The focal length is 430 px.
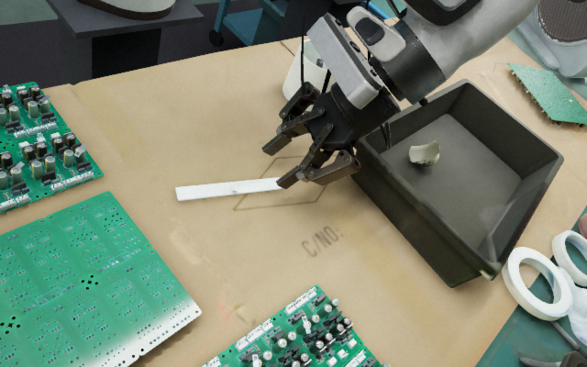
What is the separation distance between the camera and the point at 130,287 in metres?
0.419

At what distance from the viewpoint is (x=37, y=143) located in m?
0.484

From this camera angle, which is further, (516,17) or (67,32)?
(67,32)

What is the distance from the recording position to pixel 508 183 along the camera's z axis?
79.2 centimetres

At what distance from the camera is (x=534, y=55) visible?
1289 millimetres

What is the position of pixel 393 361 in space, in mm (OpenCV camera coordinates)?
(115, 206, 492)

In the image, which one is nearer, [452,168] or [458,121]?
[452,168]

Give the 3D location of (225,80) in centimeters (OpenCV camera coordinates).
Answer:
(-11.2, -17.0, 70.0)

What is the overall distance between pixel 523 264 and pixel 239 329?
47.7 cm

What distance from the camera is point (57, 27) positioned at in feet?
5.655

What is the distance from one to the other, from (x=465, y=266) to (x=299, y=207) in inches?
9.23

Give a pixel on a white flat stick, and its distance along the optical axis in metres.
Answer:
[183, 194], 0.528 metres

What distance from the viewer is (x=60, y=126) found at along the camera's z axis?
1.739ft

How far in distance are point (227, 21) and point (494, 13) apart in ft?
5.403

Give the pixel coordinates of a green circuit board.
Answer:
(544, 90)

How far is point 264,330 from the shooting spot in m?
0.456

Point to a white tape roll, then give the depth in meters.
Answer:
[571,236], 0.740 meters

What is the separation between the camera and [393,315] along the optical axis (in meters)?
0.532

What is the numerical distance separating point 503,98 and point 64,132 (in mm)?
937

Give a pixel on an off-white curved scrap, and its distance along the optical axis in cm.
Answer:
(430, 154), 70.2 cm

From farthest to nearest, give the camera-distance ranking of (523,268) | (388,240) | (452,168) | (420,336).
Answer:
(452,168) → (523,268) → (388,240) → (420,336)
